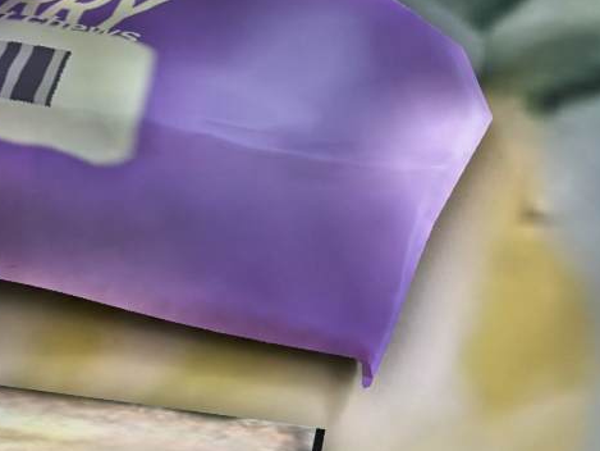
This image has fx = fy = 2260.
Check whether the distance from the camera to point (372, 262) is below 200 millimetres. no
At what distance from the camera does point (311, 140) appear, in millimeters? Say it as you would aloud. two hundred sixty-six millimetres
For this image, determine the depth of point (68, 142). In millimeters, please. Say it as you would aloud. two hundred fifty-eight millimetres
How far into the scene is point (444, 130), counting from the camera, in millimeters? Say it as you would aloud. two hundred seventy-one millimetres
How far does the camera sit from point (509, 437), in millimeters? Say it as you would aloud. two hundred fifty-eight millimetres
What distance is point (40, 41) from the camera at, in millimeters? Say it as you would aloud. two hundred sixty-two millimetres
